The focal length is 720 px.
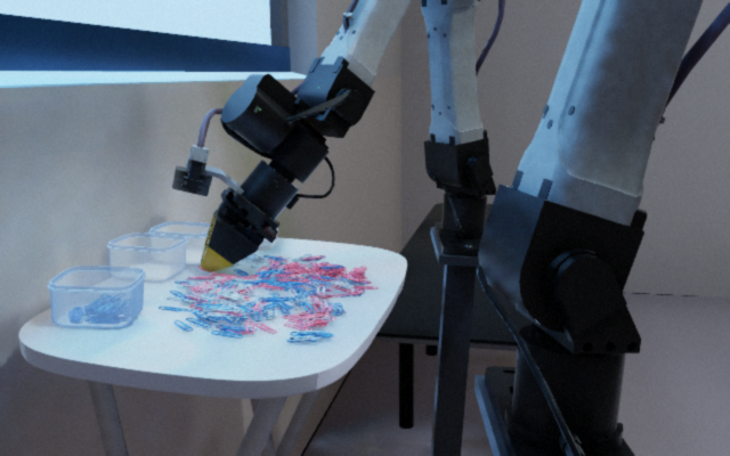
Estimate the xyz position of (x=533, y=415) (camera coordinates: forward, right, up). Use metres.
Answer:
(0.418, 0.098, -0.109)

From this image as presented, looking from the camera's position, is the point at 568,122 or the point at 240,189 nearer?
the point at 568,122

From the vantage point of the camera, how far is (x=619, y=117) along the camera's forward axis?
382 millimetres

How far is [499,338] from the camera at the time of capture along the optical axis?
122.6 centimetres

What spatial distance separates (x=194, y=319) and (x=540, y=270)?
39.1 centimetres

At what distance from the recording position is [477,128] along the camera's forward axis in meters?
0.98

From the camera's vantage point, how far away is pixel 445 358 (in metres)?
1.06

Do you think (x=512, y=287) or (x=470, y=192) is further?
(x=470, y=192)

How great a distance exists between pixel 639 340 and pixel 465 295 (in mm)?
654

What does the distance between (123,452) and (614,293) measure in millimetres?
498

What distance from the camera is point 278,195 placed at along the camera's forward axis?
0.83 meters

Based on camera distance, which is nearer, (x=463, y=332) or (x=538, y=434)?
(x=538, y=434)

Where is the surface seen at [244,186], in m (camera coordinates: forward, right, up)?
(0.837, -0.140, 0.049)

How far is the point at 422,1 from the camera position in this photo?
0.96m

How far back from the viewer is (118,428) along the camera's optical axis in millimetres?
671

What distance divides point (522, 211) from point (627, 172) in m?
0.06

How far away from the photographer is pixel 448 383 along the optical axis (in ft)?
3.51
